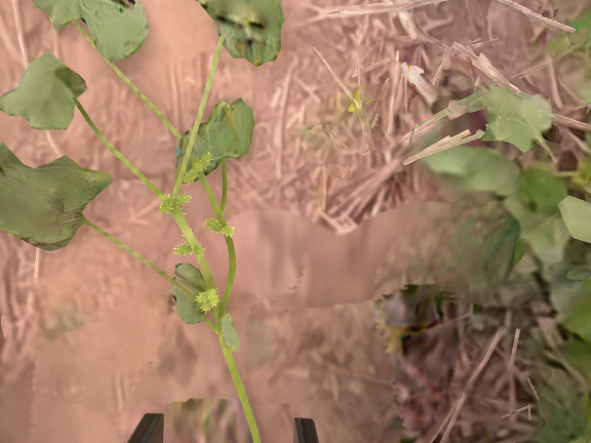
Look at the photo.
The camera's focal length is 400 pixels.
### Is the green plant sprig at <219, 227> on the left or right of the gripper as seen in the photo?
left

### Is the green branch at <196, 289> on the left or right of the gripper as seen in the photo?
left

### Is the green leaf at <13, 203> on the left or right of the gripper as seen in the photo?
left

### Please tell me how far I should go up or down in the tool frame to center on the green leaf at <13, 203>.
up: 97 mm

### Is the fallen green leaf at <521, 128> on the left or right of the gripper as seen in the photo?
right

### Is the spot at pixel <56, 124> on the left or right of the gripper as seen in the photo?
left

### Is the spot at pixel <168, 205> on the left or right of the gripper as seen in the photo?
left

